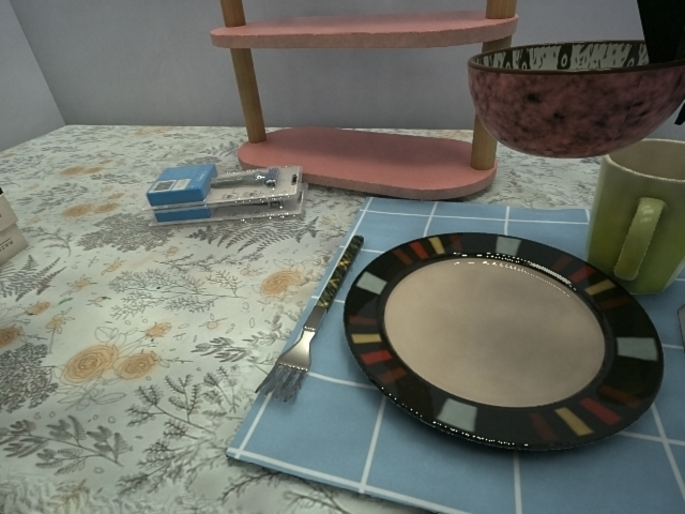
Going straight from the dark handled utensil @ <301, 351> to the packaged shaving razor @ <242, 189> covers 11.0in.
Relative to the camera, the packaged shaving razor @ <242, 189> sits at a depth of 20.7in.
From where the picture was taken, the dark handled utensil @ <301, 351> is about 12.5in away.
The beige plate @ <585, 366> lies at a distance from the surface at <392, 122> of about 23.6in.
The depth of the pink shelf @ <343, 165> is 22.7in.
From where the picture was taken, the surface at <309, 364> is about 12.1in away.
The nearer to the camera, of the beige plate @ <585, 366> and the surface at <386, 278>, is the beige plate @ <585, 366>.
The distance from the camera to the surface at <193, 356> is 13.2in.
